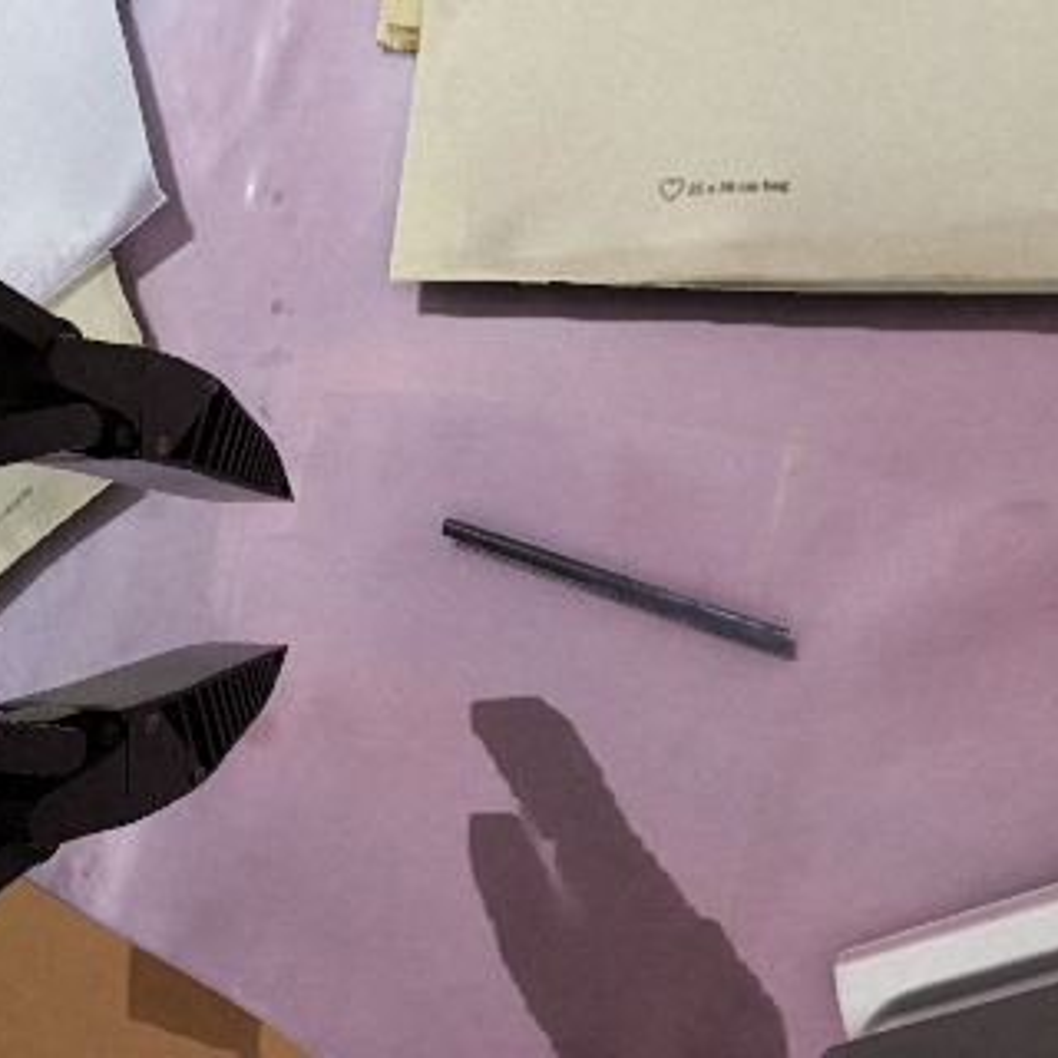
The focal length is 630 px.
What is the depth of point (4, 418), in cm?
9.2
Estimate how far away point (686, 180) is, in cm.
23.0
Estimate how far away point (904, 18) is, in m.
0.208
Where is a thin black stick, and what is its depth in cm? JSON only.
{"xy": [504, 547], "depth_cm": 25.7}
